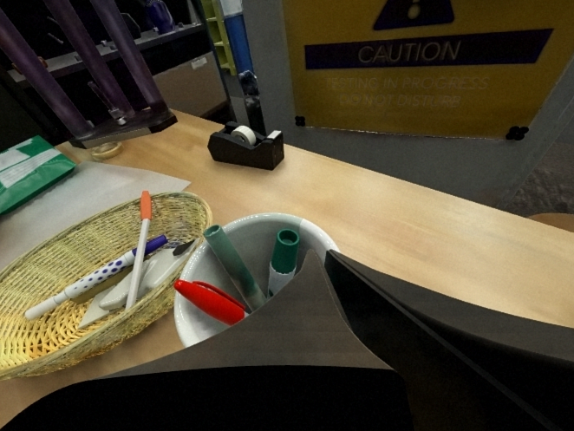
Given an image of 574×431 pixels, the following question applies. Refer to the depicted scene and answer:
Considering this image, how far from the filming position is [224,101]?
4.956 ft

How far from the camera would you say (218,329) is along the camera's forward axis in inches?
5.67

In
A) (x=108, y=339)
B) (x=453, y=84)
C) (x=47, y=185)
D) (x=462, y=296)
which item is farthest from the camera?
(x=453, y=84)

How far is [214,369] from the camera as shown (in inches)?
1.03

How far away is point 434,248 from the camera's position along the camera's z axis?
0.885ft

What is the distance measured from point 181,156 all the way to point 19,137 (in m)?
0.85

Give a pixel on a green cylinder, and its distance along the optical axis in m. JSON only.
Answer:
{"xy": [225, 250], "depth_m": 0.139}

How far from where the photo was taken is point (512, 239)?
264mm

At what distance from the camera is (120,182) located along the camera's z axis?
451 mm

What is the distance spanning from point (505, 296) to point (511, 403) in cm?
29.1

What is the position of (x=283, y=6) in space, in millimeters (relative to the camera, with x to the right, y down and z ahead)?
(-13, -787, 838)

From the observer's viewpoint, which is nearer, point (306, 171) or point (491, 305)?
point (491, 305)

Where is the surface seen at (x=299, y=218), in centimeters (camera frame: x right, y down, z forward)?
(0.8, 0.2, 14.9)

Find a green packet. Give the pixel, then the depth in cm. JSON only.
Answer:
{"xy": [16, 181], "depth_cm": 42.5}

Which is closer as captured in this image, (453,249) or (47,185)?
(453,249)

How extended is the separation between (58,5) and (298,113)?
33.29 inches

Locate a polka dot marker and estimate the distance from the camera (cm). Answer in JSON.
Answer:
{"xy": [93, 279], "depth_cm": 26.2}

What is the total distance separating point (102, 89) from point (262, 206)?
1.857 ft

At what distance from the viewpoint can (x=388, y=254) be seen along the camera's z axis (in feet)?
0.89

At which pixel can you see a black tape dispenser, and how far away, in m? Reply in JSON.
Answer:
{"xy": [269, 155], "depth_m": 0.391}

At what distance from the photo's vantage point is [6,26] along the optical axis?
1.399 ft
